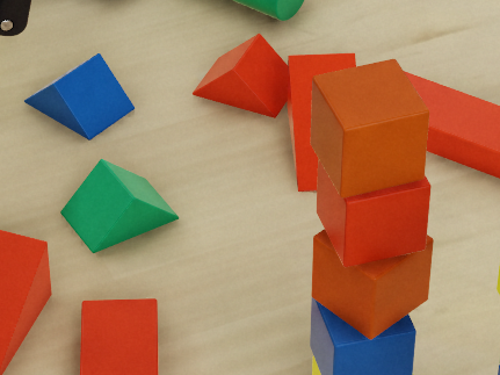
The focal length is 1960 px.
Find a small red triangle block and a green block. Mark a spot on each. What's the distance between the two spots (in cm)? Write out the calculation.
Small red triangle block: at (248, 79), depth ≈ 86.5 cm
Green block: at (139, 207), depth ≈ 80.1 cm
Offset in the image plane ≈ 7.1 cm
Depth offset = 86.5 − 80.1 = 6.4 cm
Straight-line distance = √(offset in the image plane² + depth offset²) = √(7.1² + 6.4²) = 9.6 cm
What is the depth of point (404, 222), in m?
0.64
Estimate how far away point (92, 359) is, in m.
0.74
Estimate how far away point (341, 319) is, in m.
0.67
